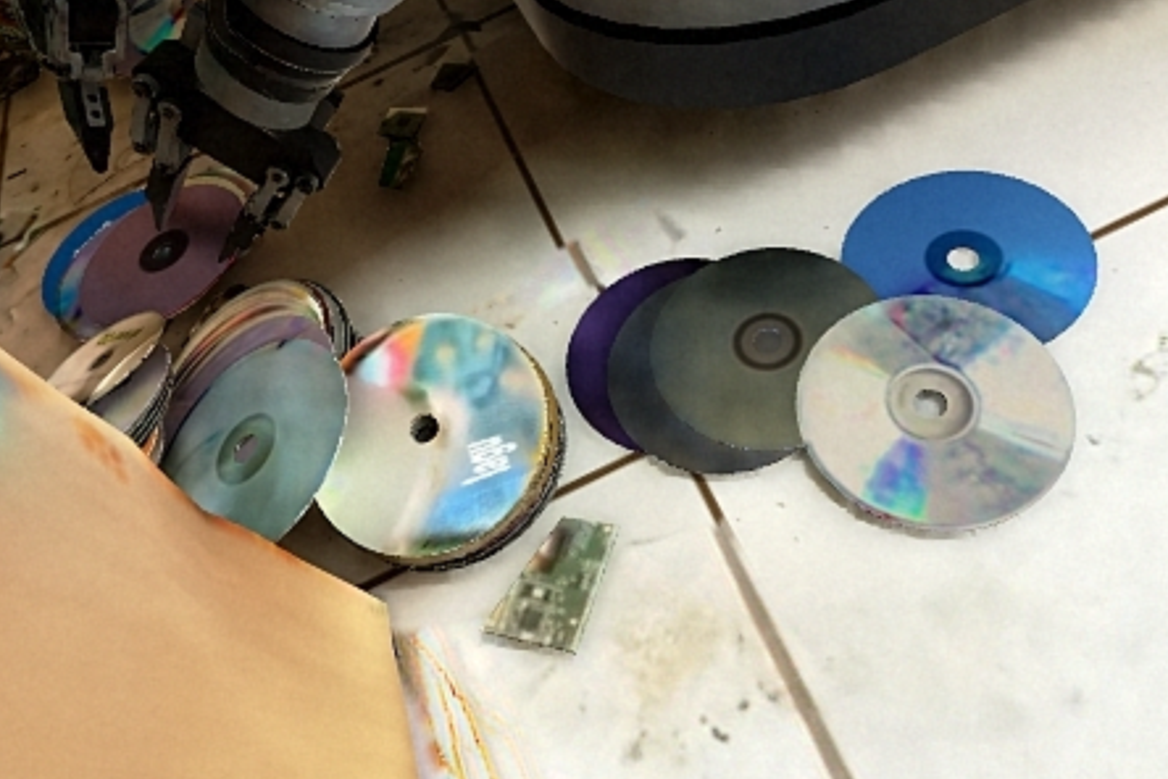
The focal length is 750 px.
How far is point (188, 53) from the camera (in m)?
0.349
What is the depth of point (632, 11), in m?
0.377
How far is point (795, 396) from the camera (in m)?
0.361
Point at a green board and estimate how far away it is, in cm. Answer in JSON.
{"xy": [535, 614], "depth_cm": 33.6}
